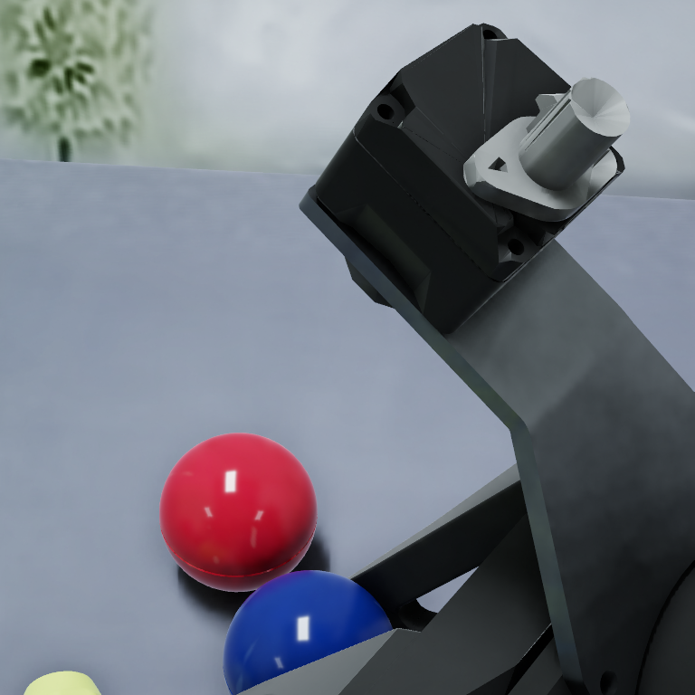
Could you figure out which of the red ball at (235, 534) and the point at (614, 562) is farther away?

red ball at (235, 534)

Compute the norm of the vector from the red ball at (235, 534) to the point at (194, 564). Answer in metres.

0.013

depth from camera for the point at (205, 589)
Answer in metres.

0.294

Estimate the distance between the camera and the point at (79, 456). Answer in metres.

0.321

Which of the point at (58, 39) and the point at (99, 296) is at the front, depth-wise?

point at (99, 296)

